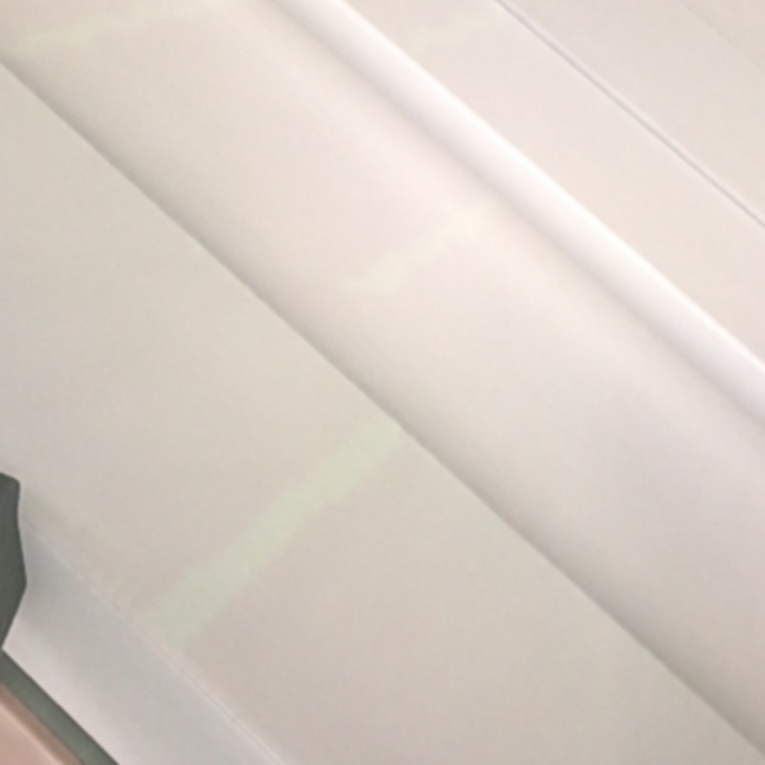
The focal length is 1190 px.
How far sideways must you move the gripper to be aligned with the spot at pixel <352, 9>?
left 2.3 centimeters
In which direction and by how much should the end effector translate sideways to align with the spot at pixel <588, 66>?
right 1.8 centimeters
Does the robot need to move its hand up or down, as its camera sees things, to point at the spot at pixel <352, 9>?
up
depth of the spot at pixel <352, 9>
about 19.5 centimeters
